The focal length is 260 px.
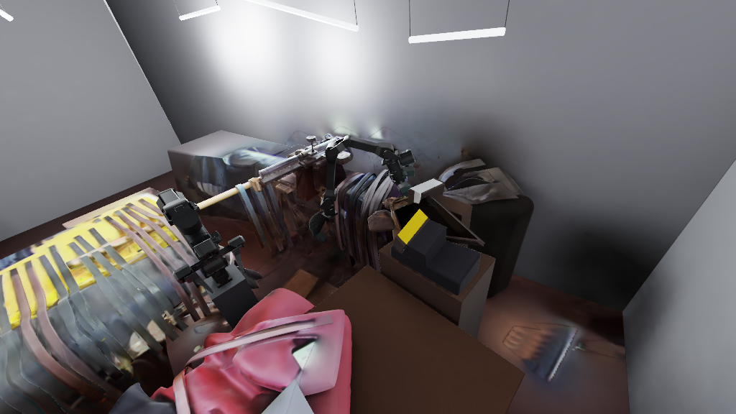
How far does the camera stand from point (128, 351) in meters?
1.058

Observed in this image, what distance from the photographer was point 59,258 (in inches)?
54.38

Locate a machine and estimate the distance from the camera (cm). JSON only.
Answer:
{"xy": [310, 173], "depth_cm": 166.2}

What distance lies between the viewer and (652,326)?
49.41 inches

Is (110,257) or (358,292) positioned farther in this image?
(110,257)

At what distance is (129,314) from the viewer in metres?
1.052

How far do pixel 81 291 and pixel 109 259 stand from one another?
24.0 cm

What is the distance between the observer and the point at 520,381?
0.768 meters

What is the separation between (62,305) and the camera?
3.393ft

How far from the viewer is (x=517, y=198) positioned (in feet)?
4.450

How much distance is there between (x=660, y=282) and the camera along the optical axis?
1.303 meters

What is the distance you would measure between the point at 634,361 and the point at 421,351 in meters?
1.282

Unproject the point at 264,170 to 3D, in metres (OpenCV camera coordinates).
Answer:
(-0.577, -0.202, 1.456)

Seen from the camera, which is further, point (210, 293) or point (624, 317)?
point (624, 317)

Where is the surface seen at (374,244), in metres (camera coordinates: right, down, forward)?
(0.036, 0.221, 1.564)

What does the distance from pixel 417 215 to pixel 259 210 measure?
138.2 centimetres

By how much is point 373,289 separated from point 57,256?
1.716 metres

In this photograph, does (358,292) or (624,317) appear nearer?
(358,292)
